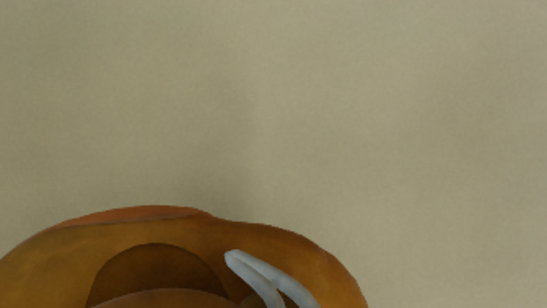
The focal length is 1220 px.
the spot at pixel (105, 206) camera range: 18.5 cm
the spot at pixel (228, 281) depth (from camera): 13.8 cm
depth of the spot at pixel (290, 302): 13.0 cm
